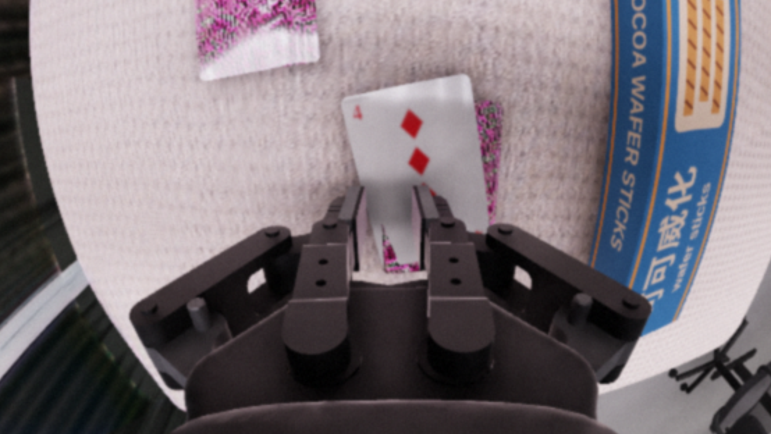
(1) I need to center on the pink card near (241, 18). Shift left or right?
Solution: left
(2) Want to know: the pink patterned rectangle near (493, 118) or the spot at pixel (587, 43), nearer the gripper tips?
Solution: pink patterned rectangle near (493, 118)
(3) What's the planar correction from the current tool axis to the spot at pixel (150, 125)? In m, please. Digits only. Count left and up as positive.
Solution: [0.125, 0.042]
